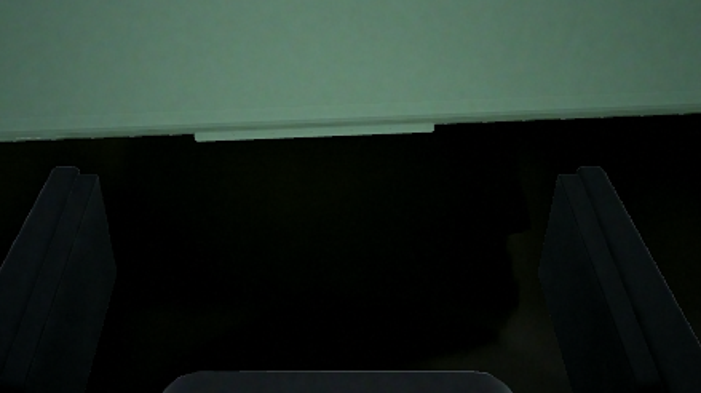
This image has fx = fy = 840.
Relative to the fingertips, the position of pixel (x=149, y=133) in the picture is higher.
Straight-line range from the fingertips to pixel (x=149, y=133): 1.3 in.
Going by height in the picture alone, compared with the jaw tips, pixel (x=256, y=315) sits lower.
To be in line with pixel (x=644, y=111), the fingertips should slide 2.0 in to the right.
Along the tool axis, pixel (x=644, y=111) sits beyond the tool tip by 0.3 in.
